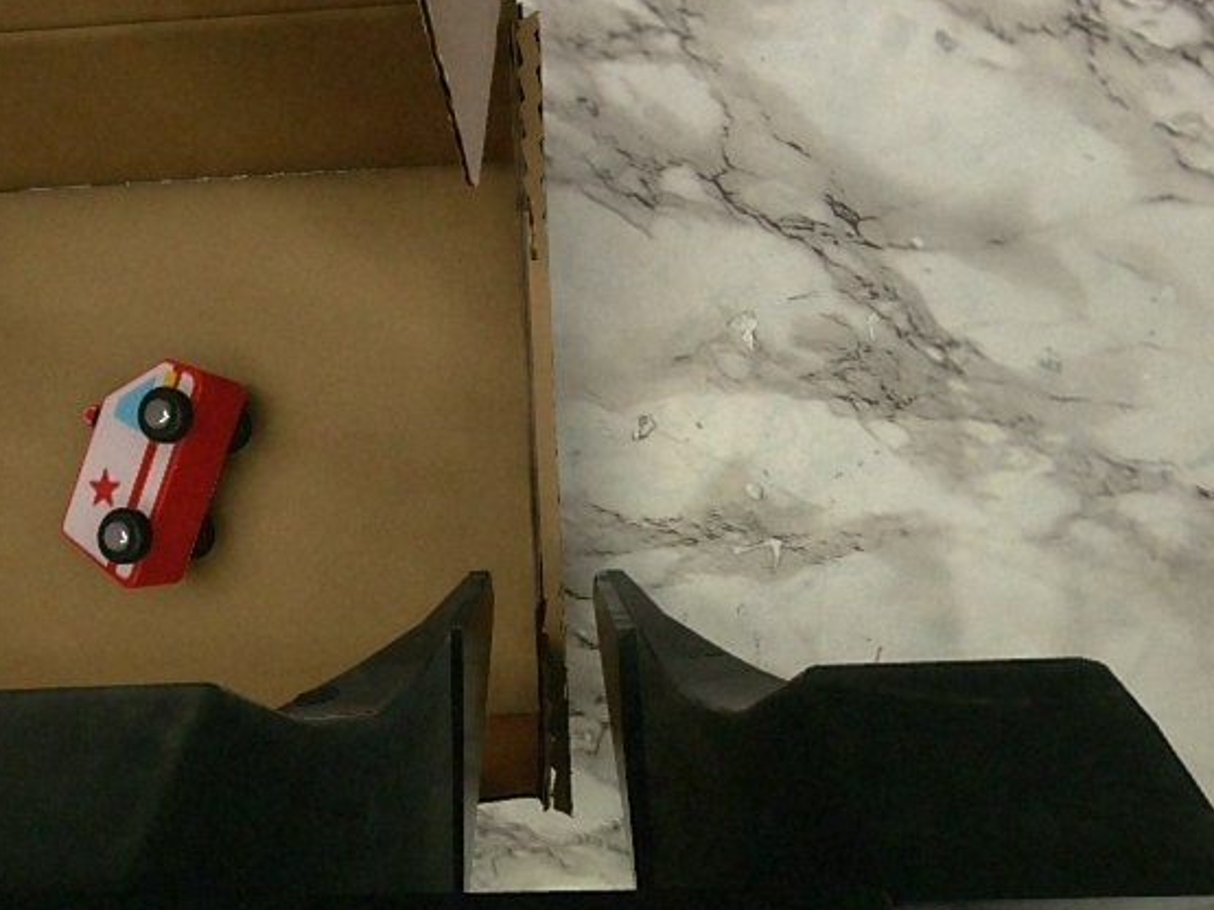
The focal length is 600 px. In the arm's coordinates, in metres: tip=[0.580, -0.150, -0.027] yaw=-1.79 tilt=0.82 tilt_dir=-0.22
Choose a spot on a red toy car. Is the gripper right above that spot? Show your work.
Red toy car: at (178, 432)
Where the gripper would land: (551, 544)
Gap right in the image ≈ -0.102 m
Gap up in the image ≈ 0.038 m
Image right, in the arm's axes = (cos(yaw), sin(yaw)) = (cos(-1.79), sin(-1.79)) = (-0.217, -0.976)
Image up, in the arm's axes = (-sin(yaw), cos(yaw)) = (0.976, -0.217)
Move = gap right × image right + gap up × image up = -0.102 × (-0.217, -0.976) + 0.038 × (0.976, -0.217) = (0.059, 0.091) m
New position = tip + move = (0.580, -0.150) + (0.059, 0.091) = (0.639, -0.059) m
Distance to move = √(0.059² + 0.091²) = 0.108 m
Lined up (within 0.02 m)? 0.108 ≥ 0.02, so no
